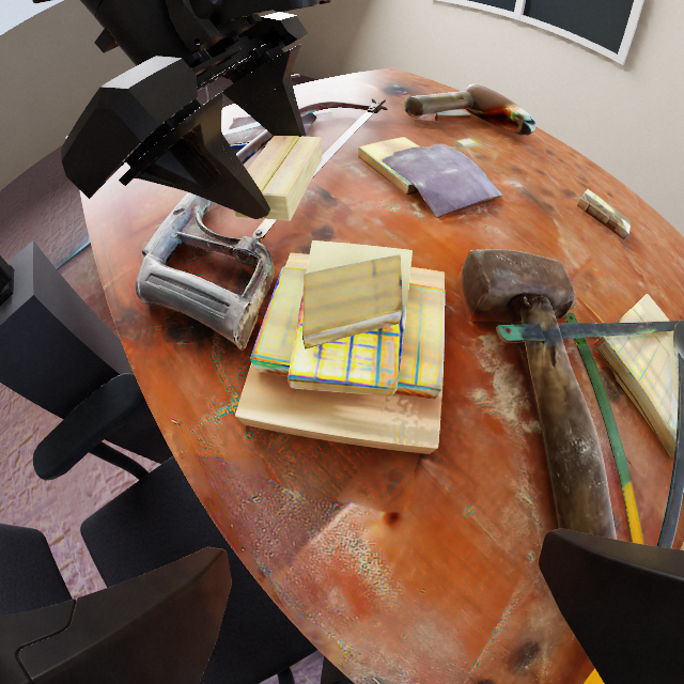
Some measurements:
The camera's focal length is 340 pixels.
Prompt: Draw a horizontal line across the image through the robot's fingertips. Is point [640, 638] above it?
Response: No.

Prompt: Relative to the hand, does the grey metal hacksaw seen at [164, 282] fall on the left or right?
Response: Looks like left.

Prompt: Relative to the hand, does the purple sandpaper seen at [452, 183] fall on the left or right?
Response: Looks like right.

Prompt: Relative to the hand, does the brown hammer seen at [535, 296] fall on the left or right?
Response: Looks like right.

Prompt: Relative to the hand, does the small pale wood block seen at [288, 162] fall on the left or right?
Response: Looks like left.

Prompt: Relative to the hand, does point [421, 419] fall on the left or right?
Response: Looks like right.

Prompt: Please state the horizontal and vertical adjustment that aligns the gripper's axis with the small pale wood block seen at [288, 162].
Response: The sideways and vertical offset from the gripper's axis to the small pale wood block seen at [288, 162] is 4.3 cm to the left and 16.0 cm up.

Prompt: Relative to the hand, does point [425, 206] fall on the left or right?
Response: Looks like right.

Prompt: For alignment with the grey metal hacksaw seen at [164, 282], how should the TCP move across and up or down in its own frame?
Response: Go 15.2 cm to the left and 10.2 cm up.

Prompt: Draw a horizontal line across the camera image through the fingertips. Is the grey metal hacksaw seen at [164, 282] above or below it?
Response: In the camera image, the grey metal hacksaw seen at [164, 282] is above the fingertips.

